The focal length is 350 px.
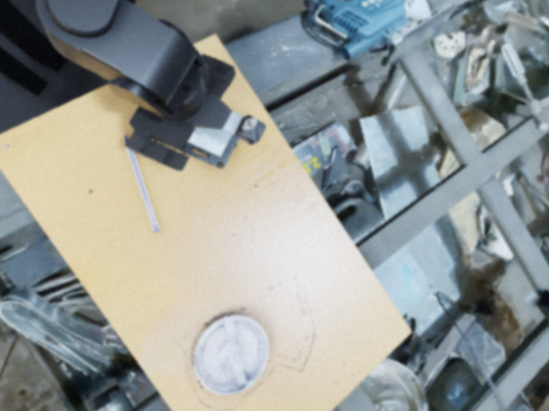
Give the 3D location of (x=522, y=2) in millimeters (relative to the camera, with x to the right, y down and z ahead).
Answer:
(837, -687, 965)

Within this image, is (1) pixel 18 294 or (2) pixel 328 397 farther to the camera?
(1) pixel 18 294

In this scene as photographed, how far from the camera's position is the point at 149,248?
0.540 m

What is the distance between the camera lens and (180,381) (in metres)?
0.543

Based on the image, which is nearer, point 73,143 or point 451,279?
point 73,143

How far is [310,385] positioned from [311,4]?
24.71 inches

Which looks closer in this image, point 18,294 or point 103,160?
point 103,160

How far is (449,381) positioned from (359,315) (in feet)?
1.663

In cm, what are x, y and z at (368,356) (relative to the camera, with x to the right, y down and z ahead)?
(15.9, 23.9, 57.7)

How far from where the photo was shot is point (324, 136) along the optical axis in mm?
862

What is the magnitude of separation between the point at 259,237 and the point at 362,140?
1.468ft

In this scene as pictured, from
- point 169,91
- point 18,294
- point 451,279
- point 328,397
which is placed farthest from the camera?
point 451,279

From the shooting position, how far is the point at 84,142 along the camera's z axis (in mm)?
532

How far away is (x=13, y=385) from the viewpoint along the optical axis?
140.6 cm

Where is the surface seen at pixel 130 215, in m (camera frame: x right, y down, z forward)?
(-0.190, 0.007, 0.538)

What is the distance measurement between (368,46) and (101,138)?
1.449 feet

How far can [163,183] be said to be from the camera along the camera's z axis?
544 mm

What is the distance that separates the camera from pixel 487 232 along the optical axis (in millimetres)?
905

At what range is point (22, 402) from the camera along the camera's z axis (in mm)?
1408

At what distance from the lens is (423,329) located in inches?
35.71

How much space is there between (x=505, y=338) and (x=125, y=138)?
105.3 centimetres

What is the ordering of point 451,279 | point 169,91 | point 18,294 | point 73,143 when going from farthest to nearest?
point 451,279
point 18,294
point 73,143
point 169,91

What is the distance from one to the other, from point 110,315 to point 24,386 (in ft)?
3.724
